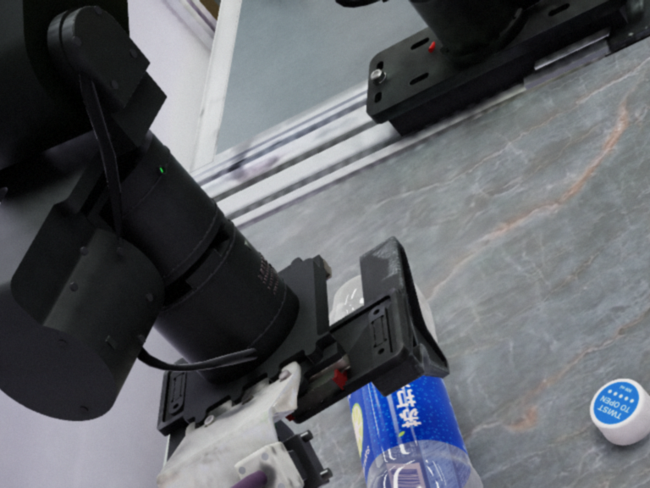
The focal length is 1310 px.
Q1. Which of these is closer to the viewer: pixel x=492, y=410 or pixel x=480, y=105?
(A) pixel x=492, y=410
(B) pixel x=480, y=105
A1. A

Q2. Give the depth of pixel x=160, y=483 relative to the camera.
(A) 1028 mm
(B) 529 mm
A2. B

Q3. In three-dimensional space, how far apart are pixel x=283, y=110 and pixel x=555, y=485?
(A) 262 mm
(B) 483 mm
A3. B

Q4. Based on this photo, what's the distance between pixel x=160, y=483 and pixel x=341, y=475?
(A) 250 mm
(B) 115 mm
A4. A

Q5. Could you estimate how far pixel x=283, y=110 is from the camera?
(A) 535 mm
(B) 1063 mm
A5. B

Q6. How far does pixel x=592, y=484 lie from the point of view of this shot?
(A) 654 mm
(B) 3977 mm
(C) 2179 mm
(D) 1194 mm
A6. A

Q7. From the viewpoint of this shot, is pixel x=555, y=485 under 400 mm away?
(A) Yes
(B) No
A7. B

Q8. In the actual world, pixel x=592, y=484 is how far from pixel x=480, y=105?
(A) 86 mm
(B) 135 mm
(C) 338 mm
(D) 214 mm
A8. C

